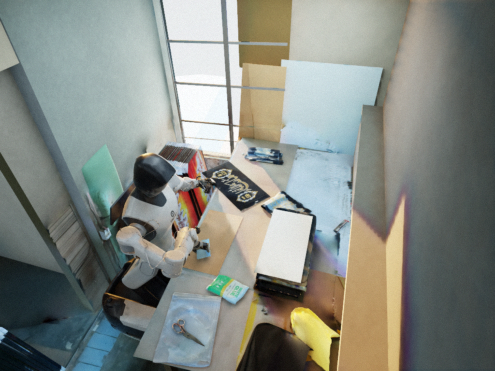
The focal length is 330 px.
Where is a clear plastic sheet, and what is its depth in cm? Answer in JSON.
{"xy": [171, 347], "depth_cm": 175.7}
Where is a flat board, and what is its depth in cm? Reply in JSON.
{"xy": [285, 263], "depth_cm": 196.9}
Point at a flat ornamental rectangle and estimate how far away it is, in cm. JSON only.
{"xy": [228, 183], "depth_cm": 277.8}
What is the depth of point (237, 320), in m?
1.873
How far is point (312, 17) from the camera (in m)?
2.521
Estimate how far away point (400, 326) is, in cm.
112.6
